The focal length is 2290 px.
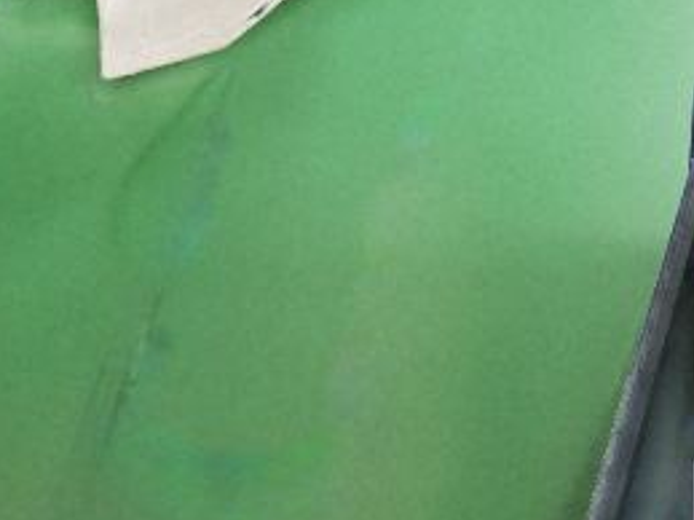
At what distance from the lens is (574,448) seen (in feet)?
2.80

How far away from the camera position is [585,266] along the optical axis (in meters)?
0.91

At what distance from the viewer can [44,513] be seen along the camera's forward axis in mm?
868

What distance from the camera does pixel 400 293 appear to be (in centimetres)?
91.0

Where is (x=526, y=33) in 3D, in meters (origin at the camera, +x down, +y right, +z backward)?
(-0.098, 0.078, -0.989)

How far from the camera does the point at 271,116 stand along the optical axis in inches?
38.56

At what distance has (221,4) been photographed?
1020mm

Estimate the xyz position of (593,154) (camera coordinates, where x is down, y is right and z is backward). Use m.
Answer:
(-0.044, 0.102, -0.942)

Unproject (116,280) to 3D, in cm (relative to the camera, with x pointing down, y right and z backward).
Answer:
(0.8, -9.4, -93.5)

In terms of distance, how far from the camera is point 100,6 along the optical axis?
1028 millimetres

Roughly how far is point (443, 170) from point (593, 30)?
0.322 ft

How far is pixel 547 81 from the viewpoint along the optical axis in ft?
3.18

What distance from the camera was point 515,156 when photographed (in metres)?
0.95
